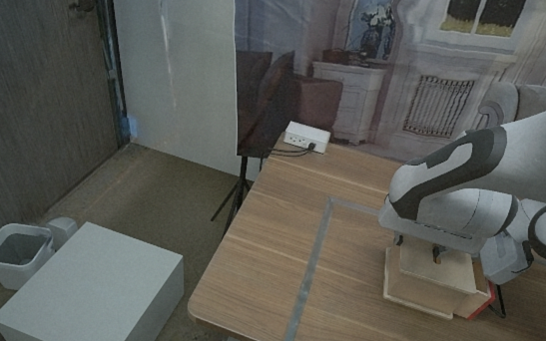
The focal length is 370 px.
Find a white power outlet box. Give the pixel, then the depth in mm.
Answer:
[309, 136], 1195 mm

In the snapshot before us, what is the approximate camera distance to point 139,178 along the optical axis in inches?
88.32

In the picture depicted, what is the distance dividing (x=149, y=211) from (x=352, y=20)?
1.520 m

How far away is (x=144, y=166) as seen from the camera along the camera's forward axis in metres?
2.341

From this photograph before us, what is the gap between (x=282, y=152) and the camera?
1.189m

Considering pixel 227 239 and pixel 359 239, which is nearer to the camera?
pixel 227 239

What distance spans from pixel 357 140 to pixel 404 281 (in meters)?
0.569

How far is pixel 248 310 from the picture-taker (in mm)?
749

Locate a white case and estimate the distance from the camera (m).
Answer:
(109, 284), 1.368 m

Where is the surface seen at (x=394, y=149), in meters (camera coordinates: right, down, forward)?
(0.396, -0.069, 1.222)

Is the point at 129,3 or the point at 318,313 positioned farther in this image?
the point at 129,3

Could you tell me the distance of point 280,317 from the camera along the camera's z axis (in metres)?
0.748

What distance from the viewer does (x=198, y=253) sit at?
1.882 m

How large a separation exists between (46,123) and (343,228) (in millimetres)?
1528

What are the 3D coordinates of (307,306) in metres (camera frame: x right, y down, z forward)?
(0.073, 0.288, 0.776)

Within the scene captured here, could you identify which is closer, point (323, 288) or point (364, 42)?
point (323, 288)

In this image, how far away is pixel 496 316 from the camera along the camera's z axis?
2.714 feet

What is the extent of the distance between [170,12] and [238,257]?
154.6 cm

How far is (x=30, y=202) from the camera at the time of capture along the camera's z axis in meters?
1.782
